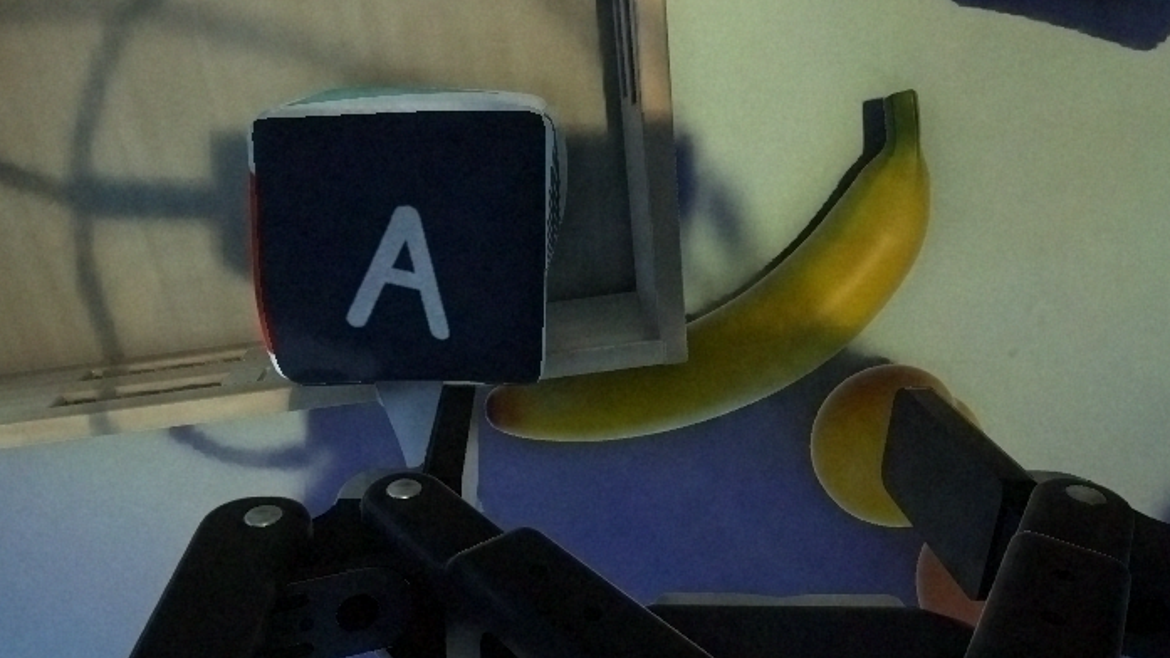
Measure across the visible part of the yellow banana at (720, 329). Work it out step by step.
Actual span: about 15.0 cm
Edges: (571, 441), (929, 174)
Apparent span = sqrt((929 - 571)^2 + (441 - 174)^2) = 447 px
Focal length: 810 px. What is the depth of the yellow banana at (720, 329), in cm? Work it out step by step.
Distance = focal length * actual span / apparent span = 810 * 15.0 / 447 = 27.2 cm
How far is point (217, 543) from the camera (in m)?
0.101
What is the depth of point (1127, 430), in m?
0.332
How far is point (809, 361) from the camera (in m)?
0.276
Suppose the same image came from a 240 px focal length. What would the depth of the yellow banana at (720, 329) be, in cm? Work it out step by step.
Distance = focal length * actual span / apparent span = 240 * 15.0 / 447 = 8.1 cm
